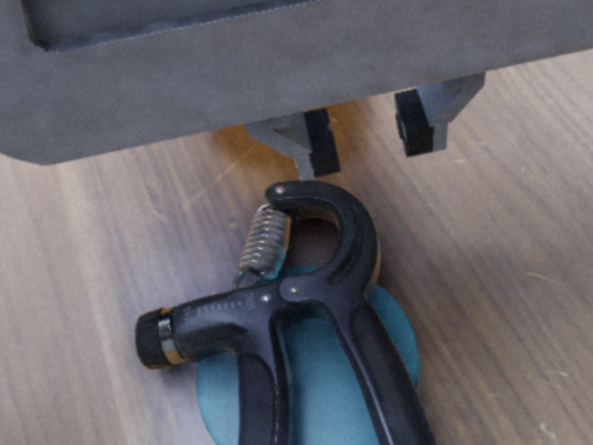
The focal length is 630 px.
* **sensor-to-spot at [34, 8] distance:** 14.4 cm
* **the black hand grip exerciser at pixel [262, 434] distance from viewpoint:** 22.2 cm
* **depth at the spot at [137, 119]:** 17.2 cm
* **depth reading for the spot at [112, 199]:** 31.4 cm
* **farther target (the spot at [0, 114], the spot at [96, 214]):** the spot at [96, 214]
* **the black hand grip exerciser at pixel [262, 434] distance from the spot at [399, 197]:** 12.2 cm
* **the spot at [399, 197] camera distance:** 28.7 cm
